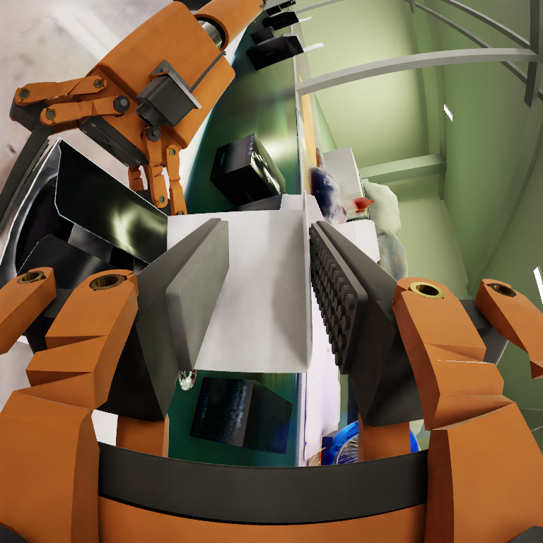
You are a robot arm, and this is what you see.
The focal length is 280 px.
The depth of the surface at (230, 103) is 46.6 centimeters.
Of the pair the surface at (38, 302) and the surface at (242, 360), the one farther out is the surface at (242, 360).
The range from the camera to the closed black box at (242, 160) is 35.7 centimeters.
